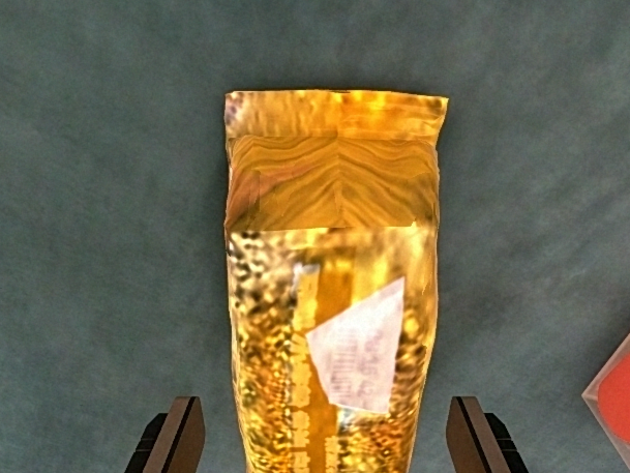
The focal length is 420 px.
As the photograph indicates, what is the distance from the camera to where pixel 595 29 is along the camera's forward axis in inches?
4.73

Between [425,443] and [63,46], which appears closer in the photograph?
[63,46]

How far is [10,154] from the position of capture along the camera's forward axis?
136 mm

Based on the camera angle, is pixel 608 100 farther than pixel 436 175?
Yes

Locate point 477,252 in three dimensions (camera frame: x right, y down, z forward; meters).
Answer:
(0.057, 0.006, 0.145)

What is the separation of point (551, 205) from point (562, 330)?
52mm

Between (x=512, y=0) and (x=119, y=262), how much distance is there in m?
0.145

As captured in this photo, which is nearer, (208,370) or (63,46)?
(63,46)

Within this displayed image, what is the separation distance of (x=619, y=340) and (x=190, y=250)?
166mm

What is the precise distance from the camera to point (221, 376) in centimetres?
16.7

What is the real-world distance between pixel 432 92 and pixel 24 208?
0.136m

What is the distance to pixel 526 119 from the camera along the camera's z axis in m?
0.129

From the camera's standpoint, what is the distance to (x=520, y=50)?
0.122m

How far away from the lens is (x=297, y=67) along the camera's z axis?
0.125 metres

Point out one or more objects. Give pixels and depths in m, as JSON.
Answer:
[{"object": "gold snack packet", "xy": [341, 466], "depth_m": 0.114}]

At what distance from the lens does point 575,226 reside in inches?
5.54

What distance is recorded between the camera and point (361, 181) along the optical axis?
0.333 feet

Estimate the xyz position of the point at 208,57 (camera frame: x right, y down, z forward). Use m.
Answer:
(-0.030, -0.049, 0.125)
